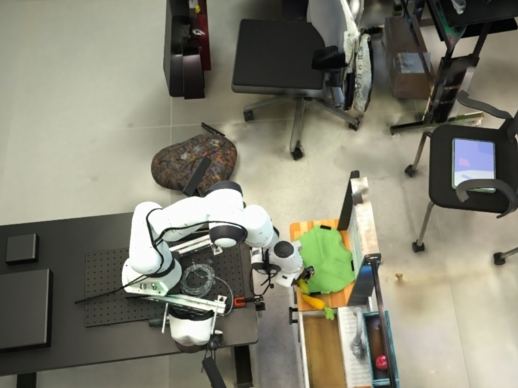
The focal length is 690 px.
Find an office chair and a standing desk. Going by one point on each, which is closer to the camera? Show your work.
Office chair: at (274, 70), depth ≈ 336.4 cm
Standing desk: at (483, 19), depth ≈ 300.9 cm
Depths: 300.9 < 336.4
Closer: standing desk
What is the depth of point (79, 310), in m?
2.62
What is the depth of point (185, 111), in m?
3.92
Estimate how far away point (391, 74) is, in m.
3.95
